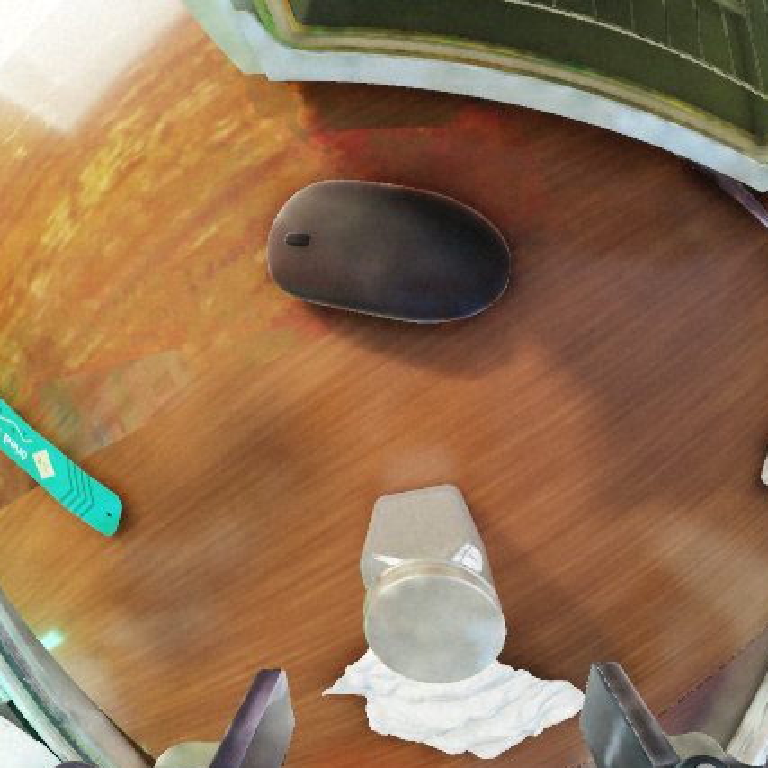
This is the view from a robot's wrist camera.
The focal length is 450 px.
How close are the fingertips to the green long flat package at pixel (31, 448), distance-wise, in m? Just the number. -> 0.283
How close are the fingertips to the black computer mouse at pixel (454, 267), distance-wise, in m? Just the number. -> 0.161
How close are the fingertips to pixel (574, 563), distance-wise, in m? Just the number. -> 0.162
How close are the fingertips to pixel (542, 375), distance-wise, in m? Just the number. -> 0.163
